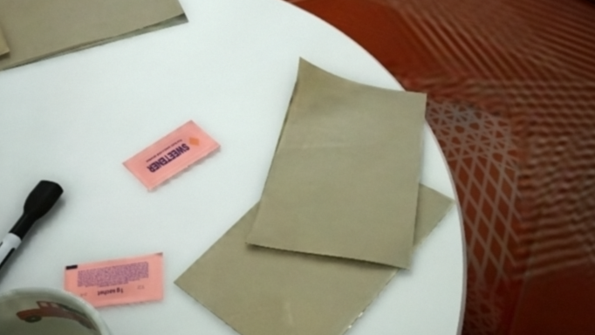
If I'm looking through this camera, how far away is the surface at 212,309?
A: 25 centimetres B: 49 centimetres
B
the camera and the pink packet near 164,167 more than 30 centimetres apart?
A: Yes B: No
A
Report the depth value at the surface at 313,207.
A: 111 centimetres B: 230 centimetres C: 53 centimetres
C
